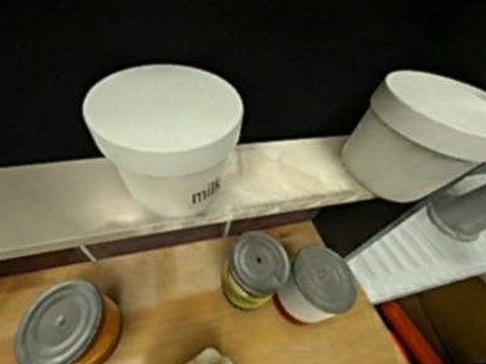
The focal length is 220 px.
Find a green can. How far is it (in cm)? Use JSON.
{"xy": [257, 277], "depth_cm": 14.7}
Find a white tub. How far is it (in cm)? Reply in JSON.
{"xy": [435, 118], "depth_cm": 8.0}
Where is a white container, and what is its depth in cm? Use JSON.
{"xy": [159, 138], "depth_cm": 6.2}
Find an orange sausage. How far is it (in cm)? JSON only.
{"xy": [390, 308], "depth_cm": 29.7}
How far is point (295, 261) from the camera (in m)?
0.156
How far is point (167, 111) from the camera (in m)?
0.071
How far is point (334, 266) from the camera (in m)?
0.156
